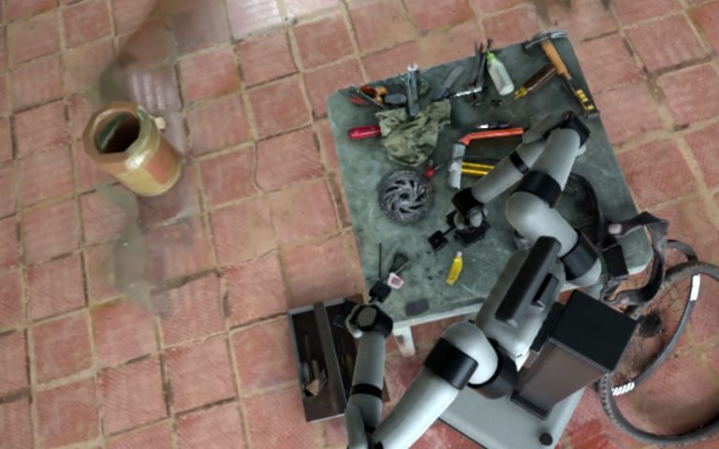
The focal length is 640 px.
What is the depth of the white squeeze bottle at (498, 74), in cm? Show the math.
Real size ≈ 12.5 cm
Edges: (490, 57), (508, 93)
Apparent size = √((508 − 490)² + (93 − 57)²) = 40 px
Distance = focal length × real size / apparent size = 640 × 12.5 / 40 = 200.0 cm
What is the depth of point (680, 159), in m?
2.521
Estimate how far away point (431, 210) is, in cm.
186.1
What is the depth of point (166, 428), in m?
2.447
